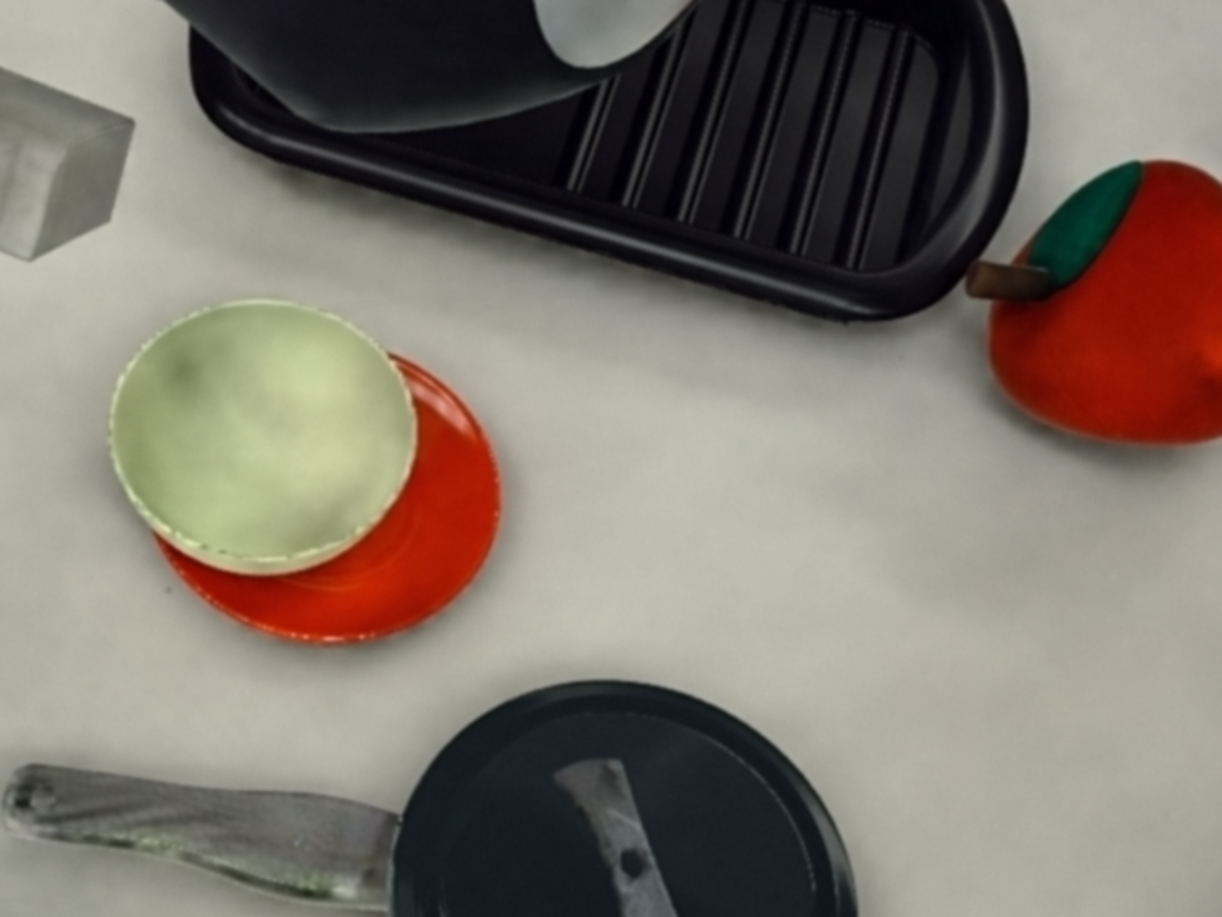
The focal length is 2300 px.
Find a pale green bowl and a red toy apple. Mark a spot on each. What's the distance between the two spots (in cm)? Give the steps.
Pale green bowl: at (253, 397), depth ≈ 64.6 cm
Red toy apple: at (1181, 333), depth ≈ 60.9 cm
Offset across the image ≈ 24.7 cm
Depth offset = 64.6 − 60.9 = 3.7 cm
Total distance = √(offset across the image² + depth offset²) = √(24.7² + 3.7²) = 25.0 cm
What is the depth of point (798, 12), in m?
0.754
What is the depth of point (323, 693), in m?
0.616
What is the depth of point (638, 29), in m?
0.306
